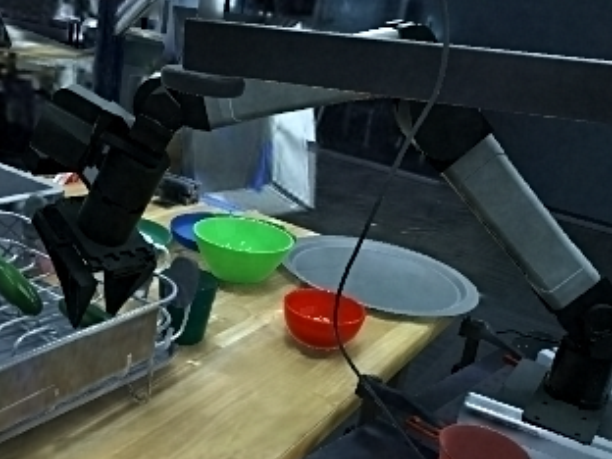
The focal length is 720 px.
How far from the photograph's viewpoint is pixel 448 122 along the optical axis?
0.653 m

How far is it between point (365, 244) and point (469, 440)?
751mm

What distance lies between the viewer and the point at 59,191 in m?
1.008

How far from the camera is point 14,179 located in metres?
1.058

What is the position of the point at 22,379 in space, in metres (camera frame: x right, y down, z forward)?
(-0.234, 0.124, 0.581)

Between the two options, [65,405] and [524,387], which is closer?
[65,405]

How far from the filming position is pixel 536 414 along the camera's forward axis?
2.429ft

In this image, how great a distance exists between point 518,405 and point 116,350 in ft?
1.406

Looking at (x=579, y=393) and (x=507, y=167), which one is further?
(x=579, y=393)

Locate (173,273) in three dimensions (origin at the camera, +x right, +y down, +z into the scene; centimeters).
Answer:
(-14.8, 4.9, 79.9)

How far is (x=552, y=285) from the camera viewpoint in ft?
2.388

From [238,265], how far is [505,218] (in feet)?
1.545

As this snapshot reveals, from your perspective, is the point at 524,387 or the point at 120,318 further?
the point at 524,387

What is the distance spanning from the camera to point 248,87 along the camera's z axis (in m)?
0.650

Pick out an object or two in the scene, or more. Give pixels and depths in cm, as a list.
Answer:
- green bowl (242, 259): 106.1 cm

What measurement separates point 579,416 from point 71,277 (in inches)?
21.33

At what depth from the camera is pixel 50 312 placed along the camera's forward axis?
2.824 feet

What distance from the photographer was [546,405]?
765 mm
